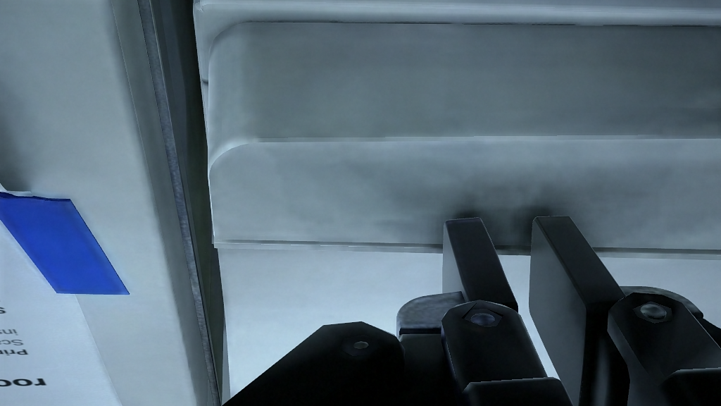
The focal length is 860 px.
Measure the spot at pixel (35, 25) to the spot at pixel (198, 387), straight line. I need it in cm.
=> 23.5
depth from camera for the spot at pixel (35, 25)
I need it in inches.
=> 7.5
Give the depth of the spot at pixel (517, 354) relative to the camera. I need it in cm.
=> 11.5
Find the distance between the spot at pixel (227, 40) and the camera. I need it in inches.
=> 6.7
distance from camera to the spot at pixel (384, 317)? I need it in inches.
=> 9.5
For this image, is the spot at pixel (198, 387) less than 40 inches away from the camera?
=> Yes
